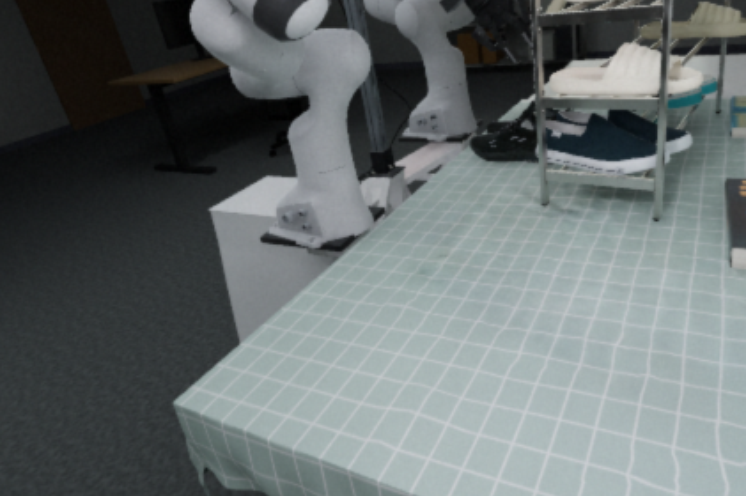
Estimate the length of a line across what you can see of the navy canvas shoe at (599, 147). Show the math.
Real size ≈ 10.6 cm
Edges: (595, 173), (604, 118)
Apparent size = √((604 − 595)² + (173 − 118)²) = 56 px
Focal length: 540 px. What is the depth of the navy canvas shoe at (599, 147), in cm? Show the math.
Depth = focal length × real size / apparent size = 540 × 10.6 / 56 = 102.2 cm
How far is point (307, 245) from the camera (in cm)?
106.6
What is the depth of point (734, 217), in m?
0.880
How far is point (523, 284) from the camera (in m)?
0.856
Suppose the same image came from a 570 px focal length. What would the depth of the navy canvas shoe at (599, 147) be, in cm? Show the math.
Depth = focal length × real size / apparent size = 570 × 10.6 / 56 = 107.9 cm
